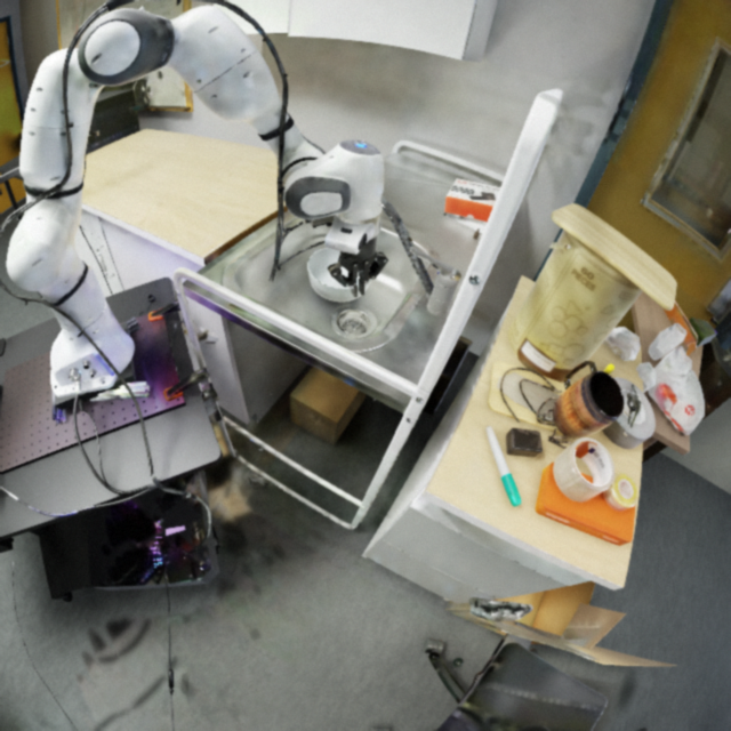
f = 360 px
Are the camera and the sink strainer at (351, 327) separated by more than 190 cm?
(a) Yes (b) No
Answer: (b)
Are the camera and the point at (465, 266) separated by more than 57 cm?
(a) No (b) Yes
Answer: (b)
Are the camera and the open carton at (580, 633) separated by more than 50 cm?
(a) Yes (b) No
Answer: (a)
